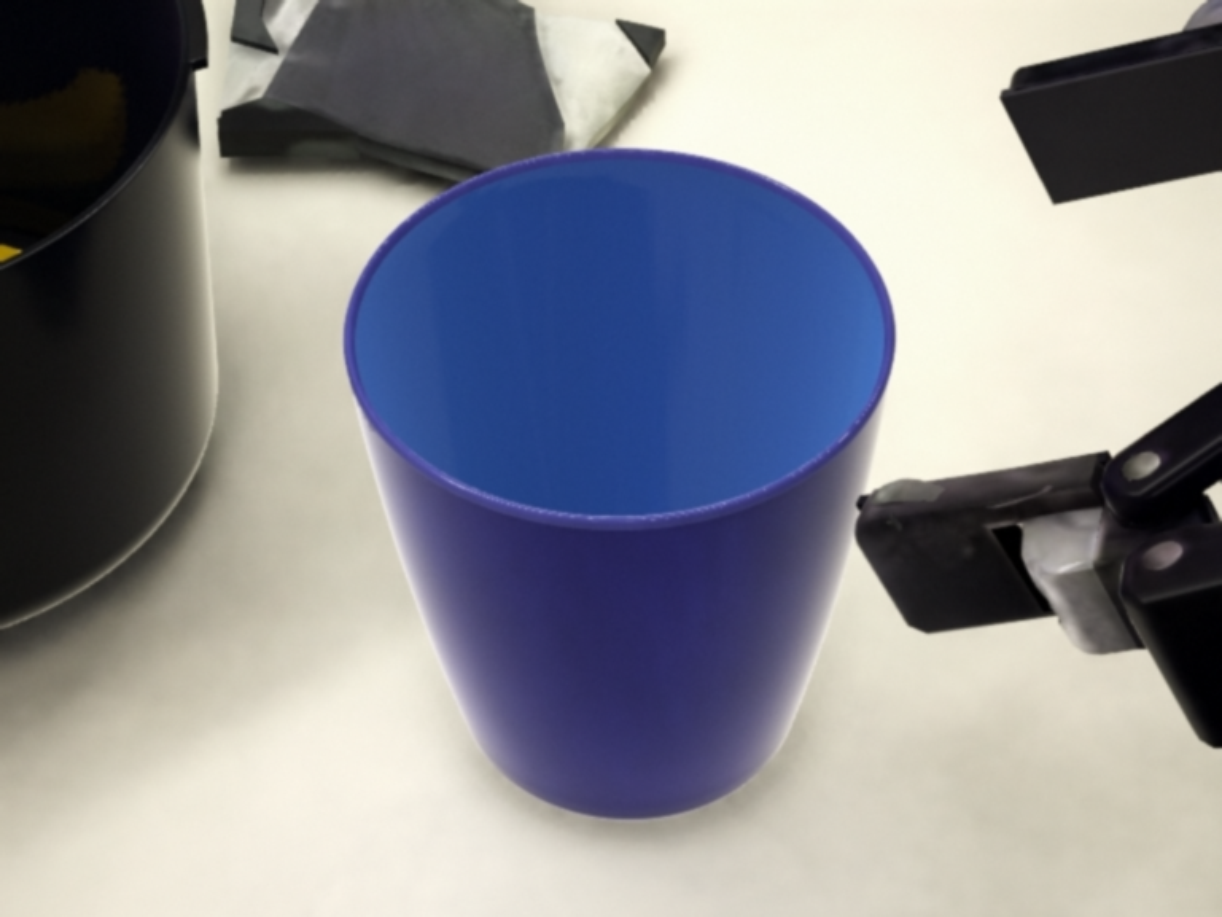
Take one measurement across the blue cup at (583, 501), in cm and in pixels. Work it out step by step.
True size ≈ 9.7 cm
Opposite edges: (520, 789), (662, 149)
Size in the image = √((662 − 520)² + (789 − 149)²) = 656 px
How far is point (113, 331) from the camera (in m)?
0.61
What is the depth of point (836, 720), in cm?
62.4
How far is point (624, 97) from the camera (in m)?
0.73
